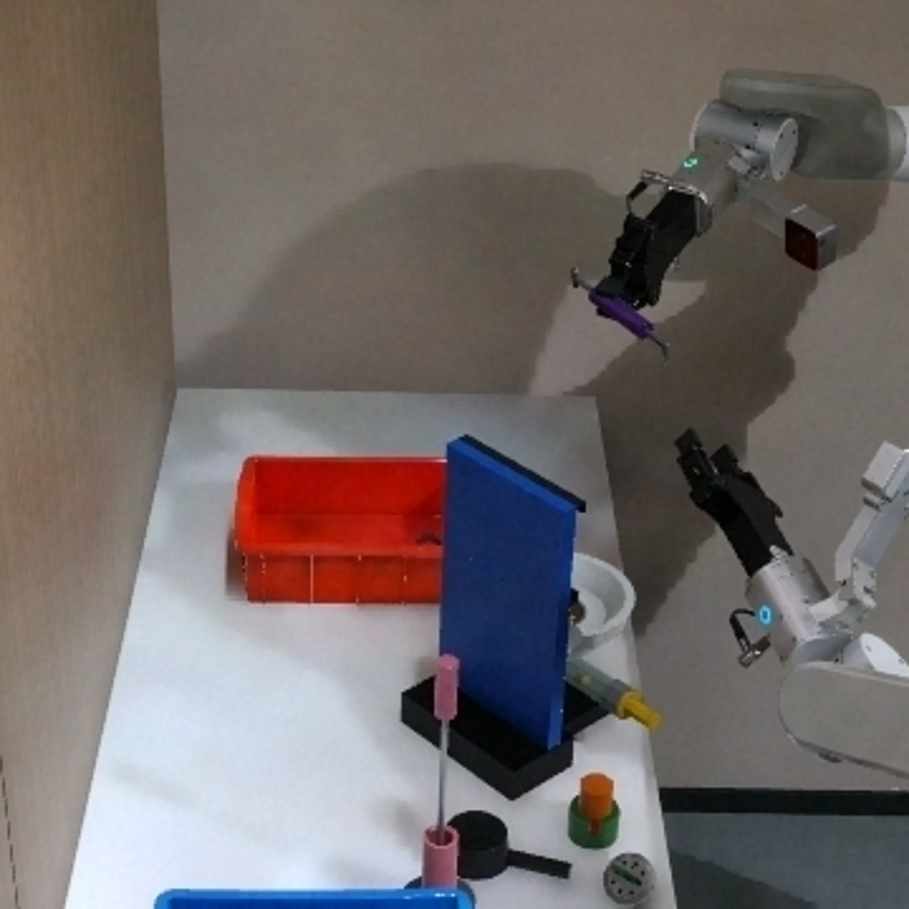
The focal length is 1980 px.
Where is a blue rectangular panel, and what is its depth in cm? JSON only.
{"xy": [508, 645], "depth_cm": 173.4}
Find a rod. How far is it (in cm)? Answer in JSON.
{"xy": [448, 688], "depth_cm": 148.9}
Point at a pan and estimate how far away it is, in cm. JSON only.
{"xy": [486, 831], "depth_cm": 165.6}
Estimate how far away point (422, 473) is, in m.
2.095
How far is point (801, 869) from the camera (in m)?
2.596
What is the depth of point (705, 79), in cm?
217.3
